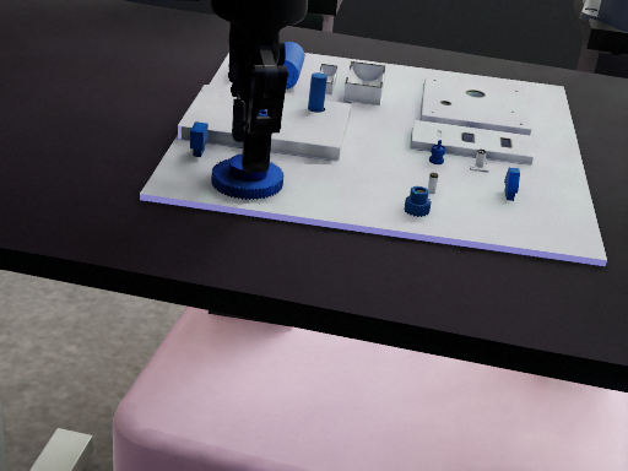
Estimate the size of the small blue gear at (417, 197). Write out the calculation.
True span ≈ 2.6 cm
Edge pixels: (417, 186), (417, 217)
Apparent span = 217 − 186 = 31 px
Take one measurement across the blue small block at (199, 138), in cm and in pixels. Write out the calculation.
True span ≈ 3.0 cm
Edge pixels: (199, 122), (199, 156)
Apparent span = 156 − 122 = 34 px
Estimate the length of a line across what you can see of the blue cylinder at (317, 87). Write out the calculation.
True span ≈ 3.9 cm
Edge pixels: (315, 112), (319, 72)
Apparent span = √((319 − 315)² + (112 − 72)²) = 40 px
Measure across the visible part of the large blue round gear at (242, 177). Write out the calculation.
True span ≈ 6.2 cm
Edge pixels: (212, 170), (281, 187)
Apparent span = √((281 − 212)² + (187 − 170)²) = 71 px
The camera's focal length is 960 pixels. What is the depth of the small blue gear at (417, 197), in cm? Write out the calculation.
Depth = focal length × true span ÷ apparent span = 960 × 2.6 ÷ 31 = 80.5 cm
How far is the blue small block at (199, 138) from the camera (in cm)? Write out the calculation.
Depth = focal length × true span ÷ apparent span = 960 × 3.0 ÷ 34 = 84.7 cm
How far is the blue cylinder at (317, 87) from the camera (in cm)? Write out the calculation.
Depth = focal length × true span ÷ apparent span = 960 × 3.9 ÷ 40 = 93.6 cm
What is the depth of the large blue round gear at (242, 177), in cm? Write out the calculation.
Depth = focal length × true span ÷ apparent span = 960 × 6.2 ÷ 71 = 83.8 cm
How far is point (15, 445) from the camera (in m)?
1.715
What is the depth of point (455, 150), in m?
0.917
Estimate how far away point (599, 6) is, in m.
1.312
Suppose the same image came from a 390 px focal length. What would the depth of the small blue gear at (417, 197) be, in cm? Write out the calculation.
Depth = focal length × true span ÷ apparent span = 390 × 2.6 ÷ 31 = 32.7 cm
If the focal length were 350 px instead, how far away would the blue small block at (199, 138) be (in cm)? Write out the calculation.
Depth = focal length × true span ÷ apparent span = 350 × 3.0 ÷ 34 = 30.9 cm
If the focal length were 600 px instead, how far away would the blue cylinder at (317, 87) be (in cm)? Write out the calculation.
Depth = focal length × true span ÷ apparent span = 600 × 3.9 ÷ 40 = 58.5 cm
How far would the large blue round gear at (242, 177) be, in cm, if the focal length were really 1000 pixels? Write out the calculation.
Depth = focal length × true span ÷ apparent span = 1000 × 6.2 ÷ 71 = 87.3 cm
